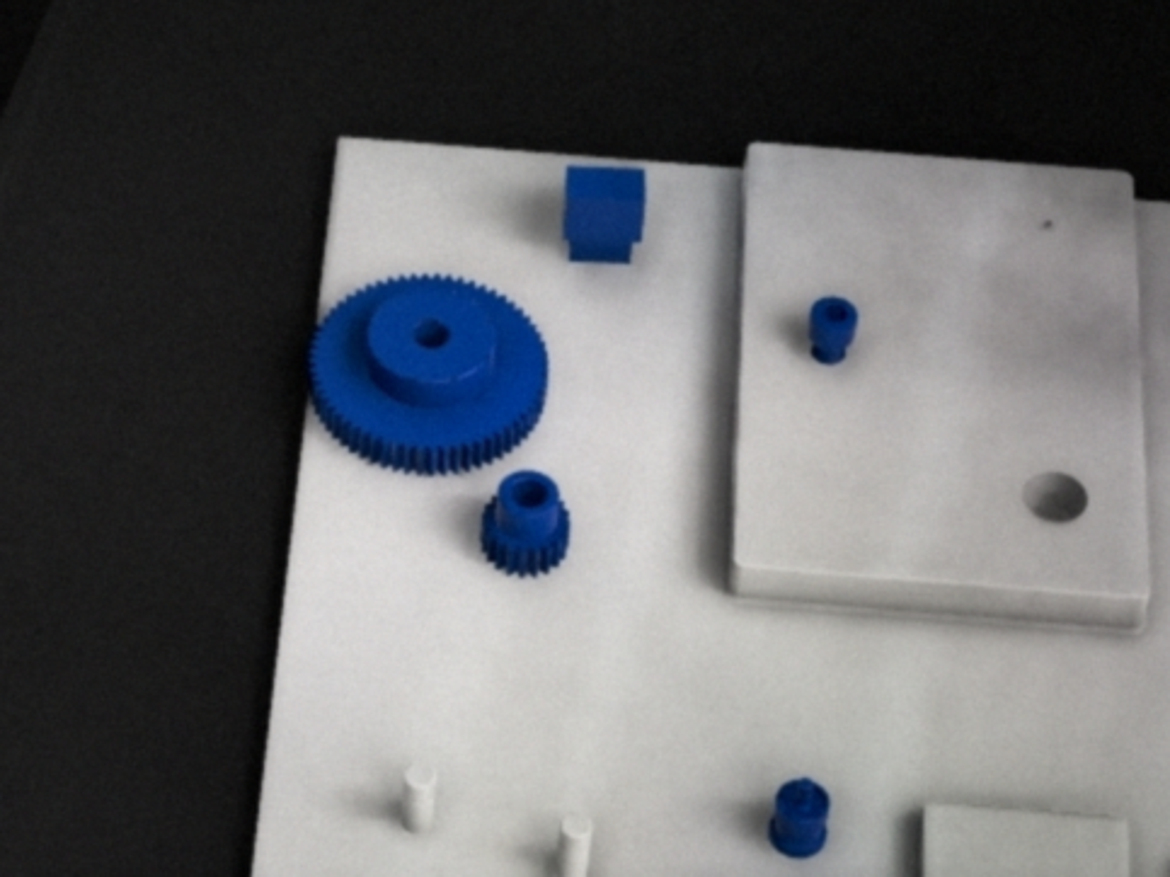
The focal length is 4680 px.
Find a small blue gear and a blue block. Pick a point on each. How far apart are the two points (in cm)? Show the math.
Small blue gear: at (541, 534), depth ≈ 117.9 cm
Blue block: at (594, 228), depth ≈ 124.6 cm
Gap across the image ≈ 8.1 cm
Depth gap = 124.6 − 117.9 = 6.7 cm
Straight-line distance = √(gap across the image² + depth gap²) = √(8.1² + 6.7²) = 10.5 cm
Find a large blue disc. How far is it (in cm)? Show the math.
Location: (386, 383)
Edges: (310, 375), (547, 375)
Apparent size = 547 − 310 = 237 px
Physical size ≈ 6.2 cm
Distance from the camera = focal length × physical size / apparent size = 4680 × 6.2 / 237 = 122.4 cm
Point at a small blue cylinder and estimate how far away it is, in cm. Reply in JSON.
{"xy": [807, 824], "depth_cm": 112.1}
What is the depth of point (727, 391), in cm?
123.0
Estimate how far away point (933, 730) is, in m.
1.159
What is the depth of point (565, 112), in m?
1.305
